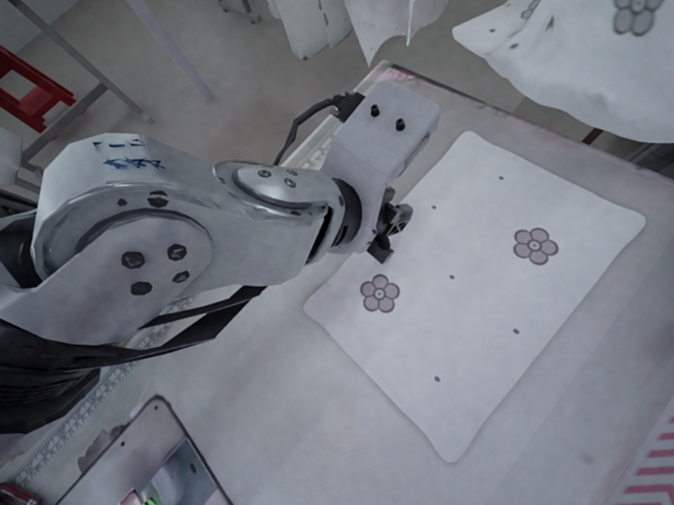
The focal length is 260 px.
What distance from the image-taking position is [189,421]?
0.285 m

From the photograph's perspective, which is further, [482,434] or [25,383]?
[482,434]

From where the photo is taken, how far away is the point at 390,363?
259 mm

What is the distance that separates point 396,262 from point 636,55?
0.947ft

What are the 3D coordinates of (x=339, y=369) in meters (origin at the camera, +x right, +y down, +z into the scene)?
(0.003, 0.124, 0.269)

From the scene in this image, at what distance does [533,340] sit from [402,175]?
22.5cm

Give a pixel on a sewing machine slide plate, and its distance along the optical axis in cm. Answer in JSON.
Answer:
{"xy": [188, 484], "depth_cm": 26.4}

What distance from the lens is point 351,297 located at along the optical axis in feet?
0.947

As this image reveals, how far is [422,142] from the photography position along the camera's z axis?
0.559ft

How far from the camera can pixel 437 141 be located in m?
0.331

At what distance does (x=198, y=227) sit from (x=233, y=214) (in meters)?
0.013

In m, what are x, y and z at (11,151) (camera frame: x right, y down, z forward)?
(-1.432, -0.445, 1.123)

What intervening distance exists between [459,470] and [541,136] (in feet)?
1.198

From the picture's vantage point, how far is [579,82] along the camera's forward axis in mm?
261

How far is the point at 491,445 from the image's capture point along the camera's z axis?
0.736ft

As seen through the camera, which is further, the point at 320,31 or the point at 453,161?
the point at 320,31

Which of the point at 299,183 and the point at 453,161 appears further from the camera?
the point at 453,161

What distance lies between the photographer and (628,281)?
0.241 m
